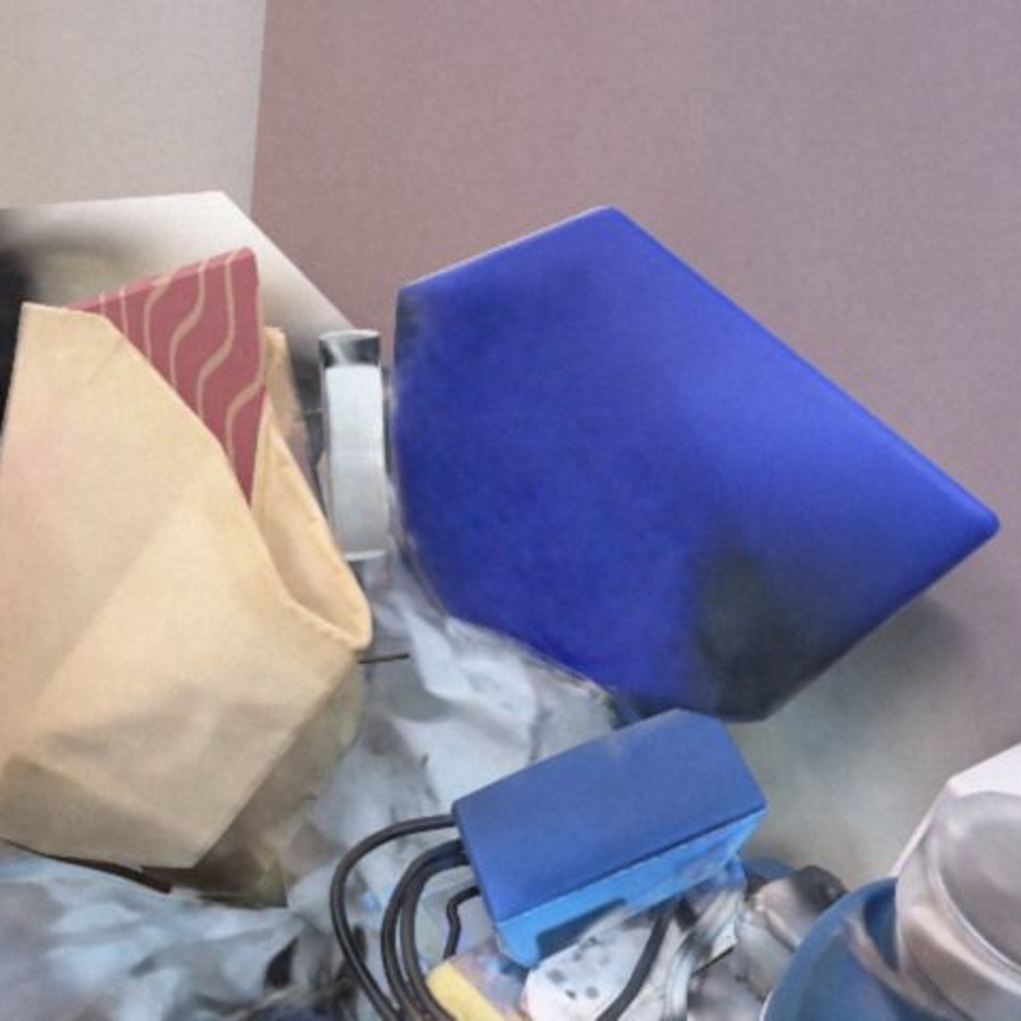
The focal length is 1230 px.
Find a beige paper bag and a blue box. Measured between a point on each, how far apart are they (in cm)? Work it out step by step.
Beige paper bag: pixel (126, 526), depth ≈ 46.7 cm
Blue box: pixel (634, 843), depth ≈ 44.6 cm
Gap across the image ≈ 22.4 cm
Depth gap = 46.7 - 44.6 = 2.1 cm
Straight-line distance = √(gap across the image² + depth gap²) = √(22.4² + 2.1²) = 22.5 cm
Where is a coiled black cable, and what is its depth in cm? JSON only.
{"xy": [349, 949], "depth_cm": 45.2}
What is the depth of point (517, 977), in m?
0.455
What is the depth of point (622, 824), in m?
0.451
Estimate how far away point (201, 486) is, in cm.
45.2
